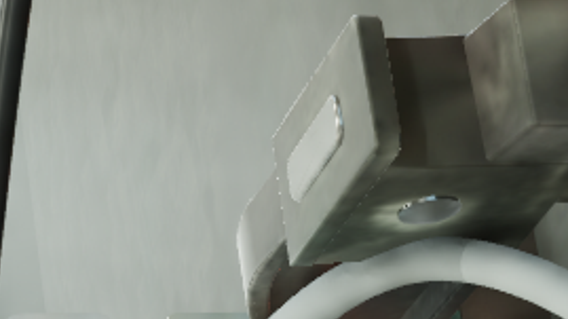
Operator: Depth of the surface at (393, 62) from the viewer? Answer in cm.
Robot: Approximately 41.6 cm.
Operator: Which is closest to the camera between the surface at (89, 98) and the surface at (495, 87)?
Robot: The surface at (495, 87).
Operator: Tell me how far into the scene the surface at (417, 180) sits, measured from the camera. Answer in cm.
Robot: Approximately 41.5 cm.
